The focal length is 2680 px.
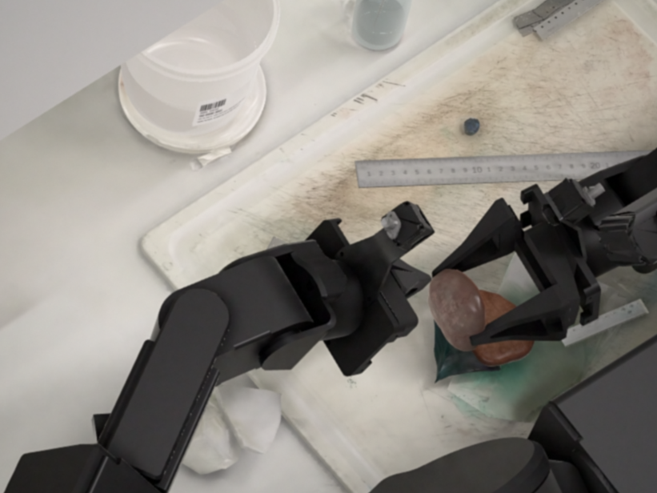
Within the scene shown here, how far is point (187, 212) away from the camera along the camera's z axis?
7.015 feet

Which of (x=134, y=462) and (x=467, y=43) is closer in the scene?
(x=134, y=462)

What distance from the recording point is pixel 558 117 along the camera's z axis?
222.9 centimetres

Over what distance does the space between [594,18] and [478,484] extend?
86.6cm

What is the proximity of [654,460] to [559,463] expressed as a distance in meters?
0.05

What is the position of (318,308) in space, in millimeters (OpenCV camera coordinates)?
(-7, 44, 1916)

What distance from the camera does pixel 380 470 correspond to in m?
2.06

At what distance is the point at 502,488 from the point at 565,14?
877 mm

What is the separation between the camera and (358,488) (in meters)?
2.04

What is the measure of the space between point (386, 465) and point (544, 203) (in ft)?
0.77

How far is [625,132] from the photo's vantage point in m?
2.23

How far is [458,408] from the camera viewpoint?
2088 millimetres

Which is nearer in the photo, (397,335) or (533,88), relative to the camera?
(397,335)

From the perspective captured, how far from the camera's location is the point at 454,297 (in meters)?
2.04

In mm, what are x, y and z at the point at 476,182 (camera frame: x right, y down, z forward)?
(121, -52, 2187)

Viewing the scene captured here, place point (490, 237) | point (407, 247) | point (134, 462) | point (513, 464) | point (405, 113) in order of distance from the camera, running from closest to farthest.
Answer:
point (513, 464), point (134, 462), point (407, 247), point (490, 237), point (405, 113)

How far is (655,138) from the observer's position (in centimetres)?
223.3
